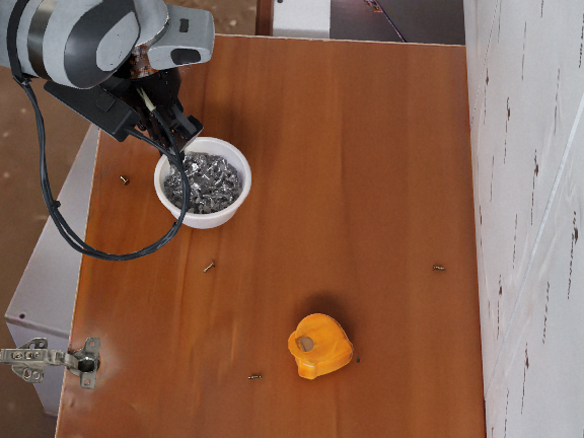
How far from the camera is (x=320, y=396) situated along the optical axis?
57.57 inches

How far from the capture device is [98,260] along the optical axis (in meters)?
1.546

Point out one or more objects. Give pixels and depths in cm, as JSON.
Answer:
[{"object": "silver cabinet hinge", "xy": [39, 359], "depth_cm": 145.9}]

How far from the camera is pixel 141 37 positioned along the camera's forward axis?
53.38 inches

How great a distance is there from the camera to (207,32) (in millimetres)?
1392

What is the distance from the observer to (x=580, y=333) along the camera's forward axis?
95.6cm

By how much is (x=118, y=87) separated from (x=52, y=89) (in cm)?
7.6

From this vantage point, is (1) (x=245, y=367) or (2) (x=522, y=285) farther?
(1) (x=245, y=367)

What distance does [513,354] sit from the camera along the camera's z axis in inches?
50.01

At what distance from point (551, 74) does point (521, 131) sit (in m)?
0.153

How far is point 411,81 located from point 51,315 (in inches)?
27.37

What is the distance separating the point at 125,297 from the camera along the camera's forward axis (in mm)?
1521

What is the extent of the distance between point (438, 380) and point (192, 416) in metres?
0.284

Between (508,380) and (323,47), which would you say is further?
(323,47)

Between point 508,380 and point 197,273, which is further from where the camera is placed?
point 197,273

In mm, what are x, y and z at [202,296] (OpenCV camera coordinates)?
(-106, 92, 1524)

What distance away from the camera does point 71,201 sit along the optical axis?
2100 millimetres

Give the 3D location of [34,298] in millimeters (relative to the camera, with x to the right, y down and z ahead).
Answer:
(-403, 125, 2010)
